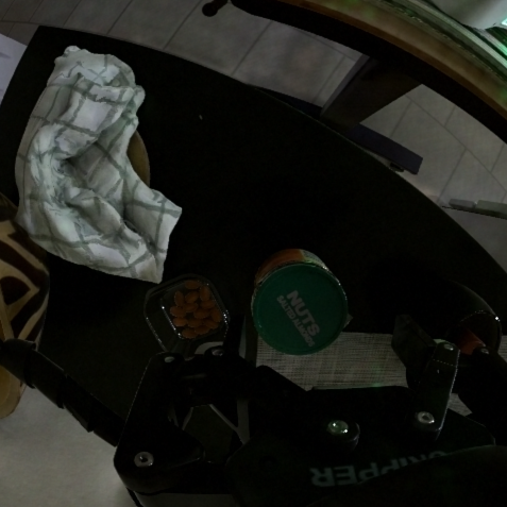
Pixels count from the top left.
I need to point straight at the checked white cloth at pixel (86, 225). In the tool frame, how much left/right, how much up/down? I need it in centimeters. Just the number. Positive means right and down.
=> (-20.1, -5.1)
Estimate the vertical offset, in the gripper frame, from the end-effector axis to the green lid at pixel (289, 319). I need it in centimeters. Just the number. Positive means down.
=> 3.8
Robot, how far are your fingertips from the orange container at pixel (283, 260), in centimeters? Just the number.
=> 10.6
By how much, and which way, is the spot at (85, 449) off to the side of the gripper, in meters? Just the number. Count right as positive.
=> -0.292
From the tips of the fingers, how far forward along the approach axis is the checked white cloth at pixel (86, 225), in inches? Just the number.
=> 3.6
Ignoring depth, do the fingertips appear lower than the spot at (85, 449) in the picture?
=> No
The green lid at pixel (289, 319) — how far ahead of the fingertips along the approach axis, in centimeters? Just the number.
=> 8.3
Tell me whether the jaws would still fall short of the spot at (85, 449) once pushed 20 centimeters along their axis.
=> No
